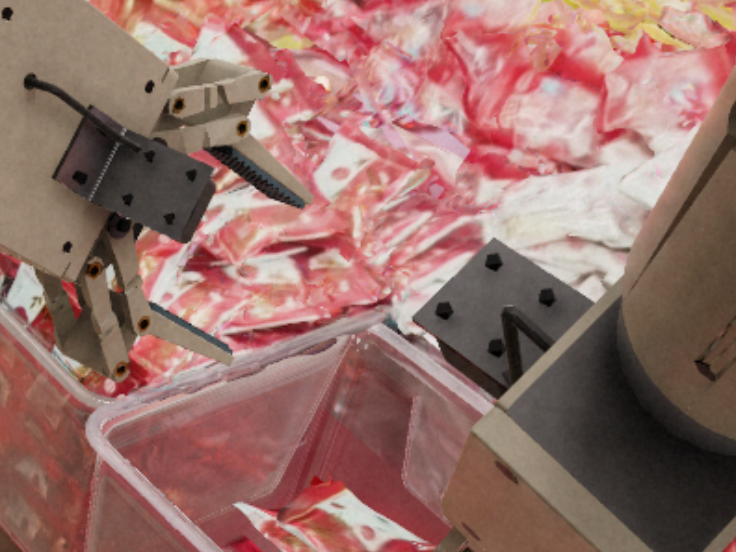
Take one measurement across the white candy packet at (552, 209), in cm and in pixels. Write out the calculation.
True size ~ 5.8 cm
Opposite edges: (494, 217), (607, 202)
Apparent size = sqrt((607 - 494)**2 + (217 - 202)**2) = 114 px
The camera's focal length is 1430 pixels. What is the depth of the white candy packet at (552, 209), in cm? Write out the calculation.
Distance from the camera = focal length * true size / apparent size = 1430 * 5.8 / 114 = 72.8 cm
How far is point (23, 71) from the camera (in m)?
0.44
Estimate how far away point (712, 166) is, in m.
0.16
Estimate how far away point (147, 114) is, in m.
0.48
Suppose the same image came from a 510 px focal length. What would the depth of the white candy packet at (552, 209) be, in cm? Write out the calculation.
Distance from the camera = focal length * true size / apparent size = 510 * 5.8 / 114 = 25.9 cm
